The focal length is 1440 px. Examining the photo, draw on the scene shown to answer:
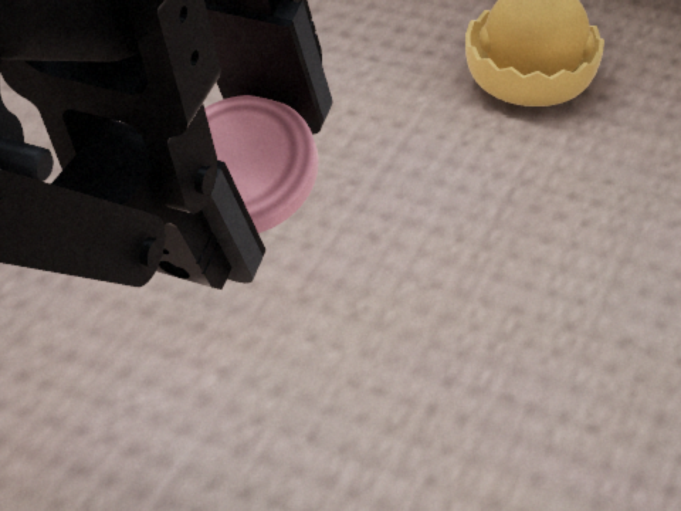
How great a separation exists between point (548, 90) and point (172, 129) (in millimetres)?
269

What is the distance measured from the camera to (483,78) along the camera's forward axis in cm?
48.1

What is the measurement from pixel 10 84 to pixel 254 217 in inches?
2.46

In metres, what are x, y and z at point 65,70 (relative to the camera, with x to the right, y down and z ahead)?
(-0.043, -0.029, 0.227)

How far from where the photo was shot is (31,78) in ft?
0.751

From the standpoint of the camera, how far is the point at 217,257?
0.271 m

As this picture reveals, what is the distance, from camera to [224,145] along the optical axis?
286mm

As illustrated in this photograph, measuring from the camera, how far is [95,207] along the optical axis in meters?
0.212

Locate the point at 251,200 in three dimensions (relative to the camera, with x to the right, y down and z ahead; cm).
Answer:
(-1.7, -1.1, 28.0)

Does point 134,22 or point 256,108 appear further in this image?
point 256,108

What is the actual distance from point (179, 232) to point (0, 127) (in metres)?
0.061

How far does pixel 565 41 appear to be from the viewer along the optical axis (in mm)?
472

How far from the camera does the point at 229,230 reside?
0.263 metres

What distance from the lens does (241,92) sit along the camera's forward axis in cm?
29.3

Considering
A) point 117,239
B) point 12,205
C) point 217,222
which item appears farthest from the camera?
point 217,222

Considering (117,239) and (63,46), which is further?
(117,239)
